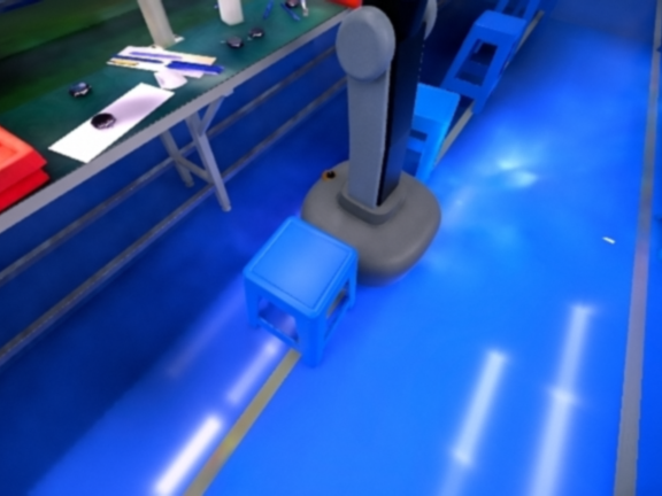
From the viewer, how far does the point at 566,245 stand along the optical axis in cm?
147.8

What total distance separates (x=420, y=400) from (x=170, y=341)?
990 mm

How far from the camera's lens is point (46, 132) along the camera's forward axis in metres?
0.542

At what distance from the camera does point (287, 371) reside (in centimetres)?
104.1

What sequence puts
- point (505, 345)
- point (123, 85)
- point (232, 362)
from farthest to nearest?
point (505, 345) → point (232, 362) → point (123, 85)

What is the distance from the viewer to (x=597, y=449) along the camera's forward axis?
3.360 ft

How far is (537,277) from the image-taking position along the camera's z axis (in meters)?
1.364

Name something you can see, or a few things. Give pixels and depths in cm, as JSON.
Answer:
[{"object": "white metal post", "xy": [156, 14], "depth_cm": 69.1}, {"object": "red tray", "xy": [7, 198], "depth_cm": 43.3}, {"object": "blue stool", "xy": [306, 272], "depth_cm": 76.5}, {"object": "white paper", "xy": [126, 108], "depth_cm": 59.9}]

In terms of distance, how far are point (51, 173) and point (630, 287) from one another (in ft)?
7.009

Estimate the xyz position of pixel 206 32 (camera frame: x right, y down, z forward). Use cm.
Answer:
(-39.2, -66.4, 81.4)

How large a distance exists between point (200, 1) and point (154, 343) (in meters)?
1.282

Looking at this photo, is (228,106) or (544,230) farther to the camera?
(228,106)

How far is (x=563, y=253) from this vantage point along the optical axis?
1.451 metres

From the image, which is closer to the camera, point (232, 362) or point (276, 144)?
point (232, 362)

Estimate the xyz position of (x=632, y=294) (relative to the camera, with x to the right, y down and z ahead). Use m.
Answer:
(1.358, 0.213, 1.363)

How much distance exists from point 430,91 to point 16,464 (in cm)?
210.4

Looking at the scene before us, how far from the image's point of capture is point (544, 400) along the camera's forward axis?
1088 mm

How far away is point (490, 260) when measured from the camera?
139.1cm
